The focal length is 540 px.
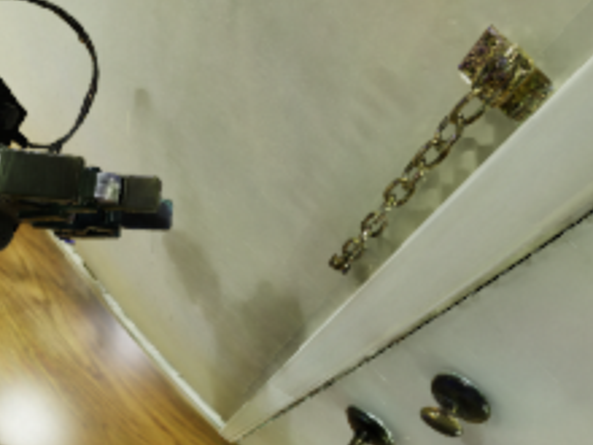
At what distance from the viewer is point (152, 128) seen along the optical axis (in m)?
0.501

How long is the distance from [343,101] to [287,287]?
0.235 meters

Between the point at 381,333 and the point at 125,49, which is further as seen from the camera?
the point at 125,49

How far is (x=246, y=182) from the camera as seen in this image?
0.423m

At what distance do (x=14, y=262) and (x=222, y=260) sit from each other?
114.5 cm

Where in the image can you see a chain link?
(392,198)

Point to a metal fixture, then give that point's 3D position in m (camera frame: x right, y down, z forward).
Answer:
(529, 87), at (0.091, -0.055, 0.197)

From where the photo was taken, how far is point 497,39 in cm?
19.6

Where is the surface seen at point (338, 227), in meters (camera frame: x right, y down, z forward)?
(0.028, 0.004, 0.366)

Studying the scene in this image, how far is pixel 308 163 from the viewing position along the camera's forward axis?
0.347m

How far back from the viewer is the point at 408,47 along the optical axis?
9.24 inches

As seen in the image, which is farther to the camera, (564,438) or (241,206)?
(241,206)

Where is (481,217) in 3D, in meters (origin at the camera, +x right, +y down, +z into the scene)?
(0.085, -0.003, 0.240)

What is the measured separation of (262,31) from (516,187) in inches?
6.86

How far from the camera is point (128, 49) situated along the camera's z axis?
450mm

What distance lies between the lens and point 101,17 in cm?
45.7

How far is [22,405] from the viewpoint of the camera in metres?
1.275

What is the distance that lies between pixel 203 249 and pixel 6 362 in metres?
1.063

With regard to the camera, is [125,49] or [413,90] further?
[125,49]
